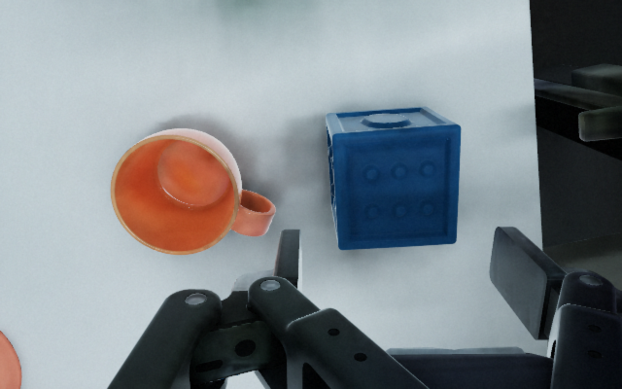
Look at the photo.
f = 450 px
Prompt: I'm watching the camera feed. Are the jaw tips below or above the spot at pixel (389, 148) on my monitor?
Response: In the camera image, the jaw tips are below the spot at pixel (389, 148).

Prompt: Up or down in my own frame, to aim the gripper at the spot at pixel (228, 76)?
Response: It's up.

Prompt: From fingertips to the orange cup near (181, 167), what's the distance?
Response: My estimate: 12.8 cm.

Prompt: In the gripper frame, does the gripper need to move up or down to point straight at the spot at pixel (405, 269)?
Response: It's down in the gripper's frame.

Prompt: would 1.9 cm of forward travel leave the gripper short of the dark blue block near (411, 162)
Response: yep

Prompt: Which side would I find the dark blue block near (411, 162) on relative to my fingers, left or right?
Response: The answer is right.

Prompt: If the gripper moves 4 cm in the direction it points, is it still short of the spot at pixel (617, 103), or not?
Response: yep

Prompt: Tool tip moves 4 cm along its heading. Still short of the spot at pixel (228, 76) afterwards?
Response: yep

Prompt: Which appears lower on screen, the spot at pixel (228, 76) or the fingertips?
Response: The fingertips are lower in the picture.

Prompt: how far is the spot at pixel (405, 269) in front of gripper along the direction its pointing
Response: Close to 8.4 cm.

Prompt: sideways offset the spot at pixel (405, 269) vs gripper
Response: From here, 2.6 cm to the right.

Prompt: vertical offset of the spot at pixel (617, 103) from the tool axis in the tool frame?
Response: Shift 3.9 cm up.

